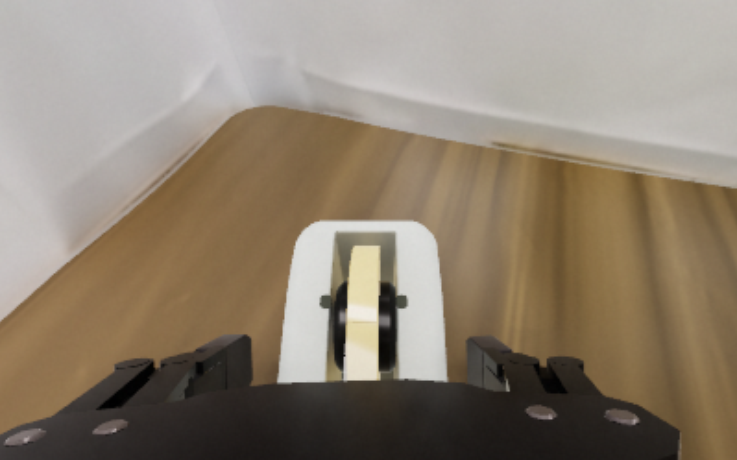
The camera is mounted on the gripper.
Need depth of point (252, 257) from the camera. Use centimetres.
About 19.3 centimetres
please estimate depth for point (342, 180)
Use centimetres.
About 23.5 centimetres
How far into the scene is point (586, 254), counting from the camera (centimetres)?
About 18.7 centimetres
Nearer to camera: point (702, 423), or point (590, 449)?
Point (590, 449)
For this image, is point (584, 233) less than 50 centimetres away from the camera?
Yep
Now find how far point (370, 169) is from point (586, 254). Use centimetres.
About 13.8 centimetres
